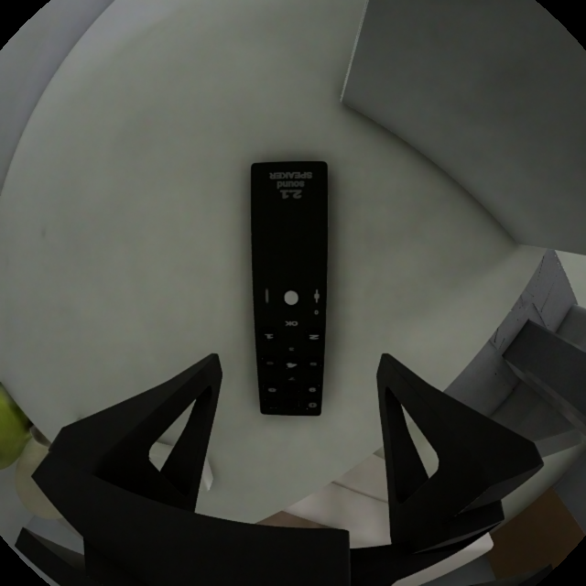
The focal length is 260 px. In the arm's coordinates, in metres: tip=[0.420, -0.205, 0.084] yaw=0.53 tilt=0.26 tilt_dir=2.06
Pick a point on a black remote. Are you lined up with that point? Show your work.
Black remote: at (285, 363)
Where the gripper would land: (300, 337)
Gap right in the image ≈ -0.007 m
Gap up in the image ≈ -0.017 m
Image right, in the arm's axes = (cos(yaw), sin(yaw)) = (cos(0.53), sin(0.53)) = (0.863, 0.506)
Image up, in the arm's axes = (-sin(yaw), cos(yaw)) = (-0.506, 0.863)
Move = gap right × image right + gap up × image up = -0.007 × (0.863, 0.506) + (-0.017) × (-0.506, 0.863) = (0.003, -0.018) m
New position = tip + move = (0.420, -0.205) + (0.003, -0.018) = (0.423, -0.223) m
Length of the move = √(0.003² + (-0.018)²) = 0.018 m
Lined up (within 0.02 m)? 0.018 < 0.02, so yes
